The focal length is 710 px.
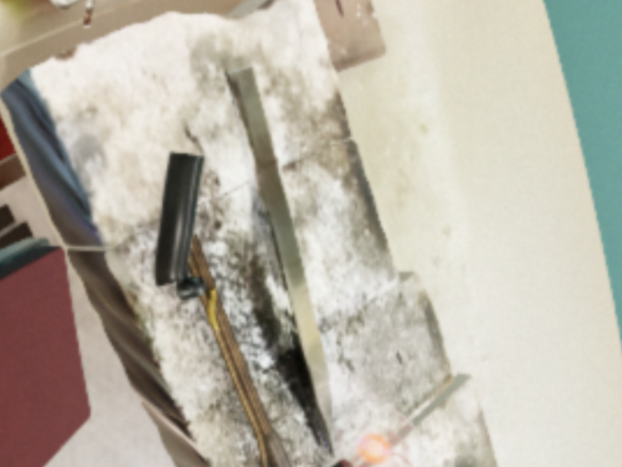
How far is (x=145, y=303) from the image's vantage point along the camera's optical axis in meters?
0.353

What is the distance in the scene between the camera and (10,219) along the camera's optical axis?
1.604 ft

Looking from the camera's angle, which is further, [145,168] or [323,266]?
[323,266]

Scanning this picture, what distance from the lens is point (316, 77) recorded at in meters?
0.415

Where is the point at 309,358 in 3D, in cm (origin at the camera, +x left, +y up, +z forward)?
(0.1, -7.3, 40.8)

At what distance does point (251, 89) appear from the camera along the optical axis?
38.4 cm

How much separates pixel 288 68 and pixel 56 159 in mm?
143

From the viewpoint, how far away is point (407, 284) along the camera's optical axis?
47.2 centimetres

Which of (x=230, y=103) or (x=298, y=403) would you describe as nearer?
(x=230, y=103)

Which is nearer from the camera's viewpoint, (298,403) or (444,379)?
(298,403)

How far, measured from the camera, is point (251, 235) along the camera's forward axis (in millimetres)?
392

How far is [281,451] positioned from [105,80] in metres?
0.225

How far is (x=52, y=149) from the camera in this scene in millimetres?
333

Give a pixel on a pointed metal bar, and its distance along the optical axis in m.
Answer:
(293, 293), 0.401 m

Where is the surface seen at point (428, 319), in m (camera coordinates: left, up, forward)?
(-0.082, -0.060, 0.485)

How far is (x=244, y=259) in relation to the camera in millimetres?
390

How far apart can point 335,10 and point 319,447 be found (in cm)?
29.9

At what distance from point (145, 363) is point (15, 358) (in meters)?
0.310
